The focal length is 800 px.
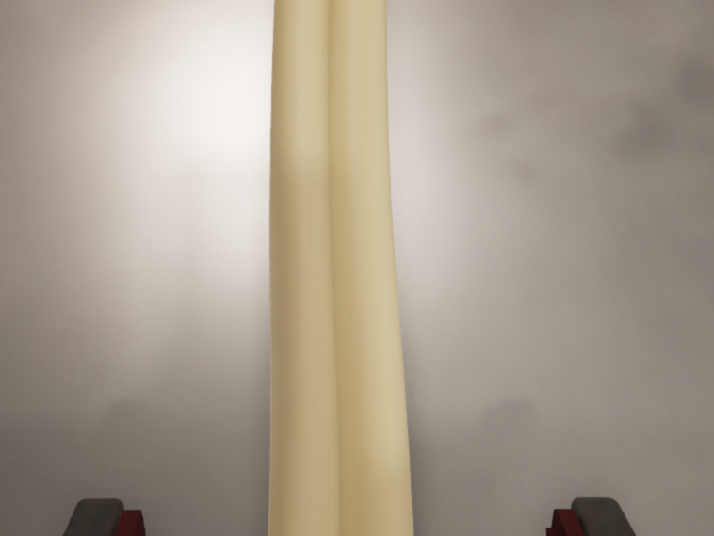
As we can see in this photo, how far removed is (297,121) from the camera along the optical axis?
0.419ft

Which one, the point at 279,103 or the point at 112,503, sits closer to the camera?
the point at 112,503

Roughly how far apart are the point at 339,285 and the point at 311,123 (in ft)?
0.091

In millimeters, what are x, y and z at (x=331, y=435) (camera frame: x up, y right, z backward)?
(-23, -4, -112)

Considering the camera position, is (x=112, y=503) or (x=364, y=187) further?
(x=364, y=187)

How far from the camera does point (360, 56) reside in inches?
5.19

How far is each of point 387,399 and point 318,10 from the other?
0.221ft

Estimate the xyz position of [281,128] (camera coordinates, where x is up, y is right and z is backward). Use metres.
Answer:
(0.023, -0.012, -0.128)

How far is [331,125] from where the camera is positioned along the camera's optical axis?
12.9 centimetres

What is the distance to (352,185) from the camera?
0.124 meters

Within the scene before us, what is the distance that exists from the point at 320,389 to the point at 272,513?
0.018 m

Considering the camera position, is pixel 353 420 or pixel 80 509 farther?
pixel 353 420

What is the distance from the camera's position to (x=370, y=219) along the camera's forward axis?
12.3 cm

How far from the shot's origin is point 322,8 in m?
0.136

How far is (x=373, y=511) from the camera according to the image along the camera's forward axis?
0.109m

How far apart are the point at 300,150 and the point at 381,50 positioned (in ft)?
0.080

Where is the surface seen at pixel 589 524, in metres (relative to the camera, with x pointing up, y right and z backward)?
(-0.028, 0.026, -0.093)

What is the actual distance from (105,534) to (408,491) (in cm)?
4.2

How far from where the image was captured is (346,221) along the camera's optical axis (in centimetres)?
12.2

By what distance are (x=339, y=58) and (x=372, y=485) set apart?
0.223 ft

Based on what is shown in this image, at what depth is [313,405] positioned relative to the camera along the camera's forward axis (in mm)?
113
